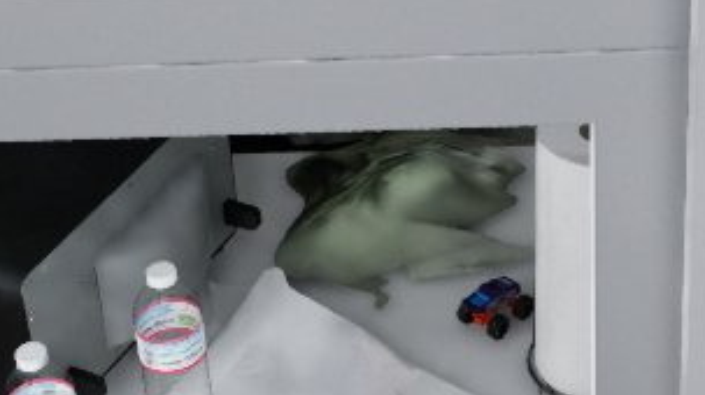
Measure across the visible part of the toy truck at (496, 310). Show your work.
Real span ≈ 5.0 cm
Opposite edges: (479, 288), (509, 327)
Span in the image = √((509 − 479)² + (327 − 288)²) = 49 px
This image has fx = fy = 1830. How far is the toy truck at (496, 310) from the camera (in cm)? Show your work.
Depth = focal length × real span ÷ span in the image = 1830 × 5.0 ÷ 49 = 186.7 cm
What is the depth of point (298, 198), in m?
2.094
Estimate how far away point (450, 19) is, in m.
0.942
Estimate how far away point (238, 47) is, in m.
0.953
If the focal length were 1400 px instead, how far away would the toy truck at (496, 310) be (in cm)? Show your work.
Depth = focal length × real span ÷ span in the image = 1400 × 5.0 ÷ 49 = 142.9 cm
